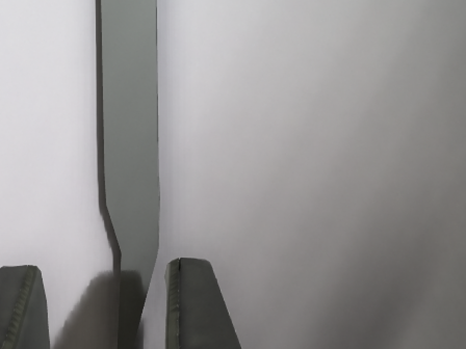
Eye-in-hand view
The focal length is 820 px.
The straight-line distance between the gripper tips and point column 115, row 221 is 25 millimetres.
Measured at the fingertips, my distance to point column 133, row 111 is 32 millimetres.
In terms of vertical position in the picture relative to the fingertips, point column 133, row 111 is further up.
